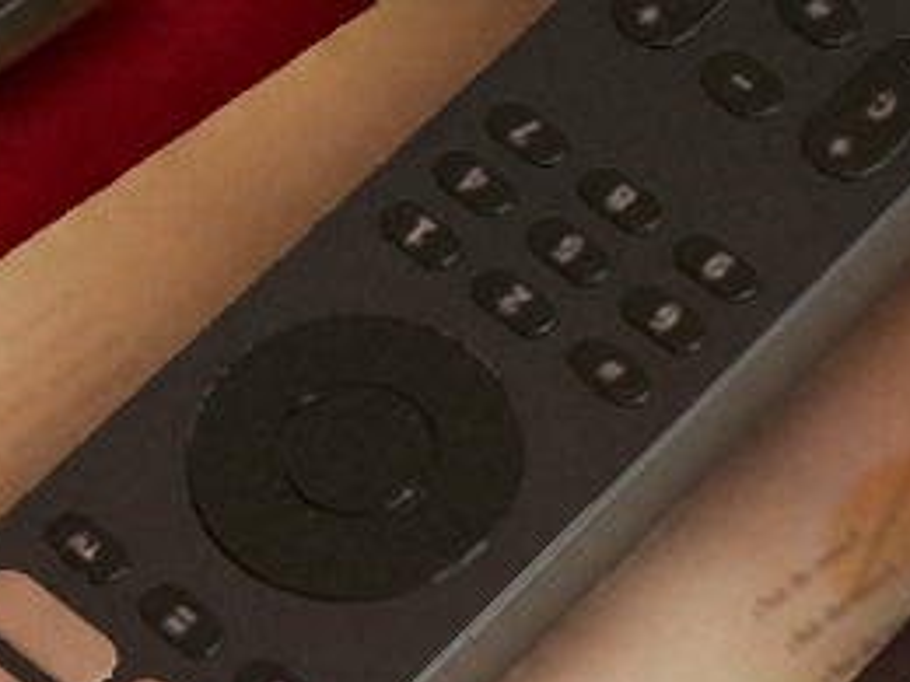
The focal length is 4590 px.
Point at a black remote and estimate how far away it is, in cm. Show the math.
Pixel: (145, 603)
Endpoints: (269, 268), (587, 596)
Apparent size = sqrt((587 - 269)^2 + (596 - 268)^2) = 457 px
True size: about 4.4 cm
Depth = focal length * true size / apparent size = 4590 * 4.4 / 457 = 44.2 cm
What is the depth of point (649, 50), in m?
0.452
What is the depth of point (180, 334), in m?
0.454
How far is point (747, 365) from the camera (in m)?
0.436
